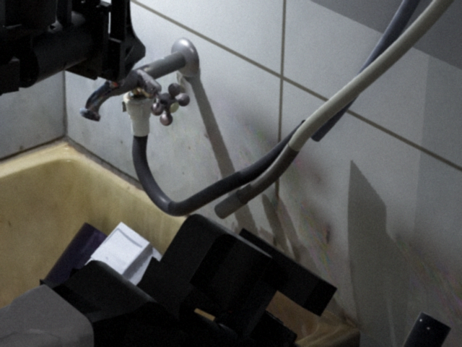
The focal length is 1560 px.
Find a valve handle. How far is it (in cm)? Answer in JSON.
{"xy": [183, 98], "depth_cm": 186.3}
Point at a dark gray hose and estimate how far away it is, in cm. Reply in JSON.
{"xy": [263, 164], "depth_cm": 178.8}
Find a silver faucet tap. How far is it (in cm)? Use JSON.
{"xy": [142, 99], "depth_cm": 188.5}
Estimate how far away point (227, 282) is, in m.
1.12
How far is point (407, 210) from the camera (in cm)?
170.0
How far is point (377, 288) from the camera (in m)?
1.78
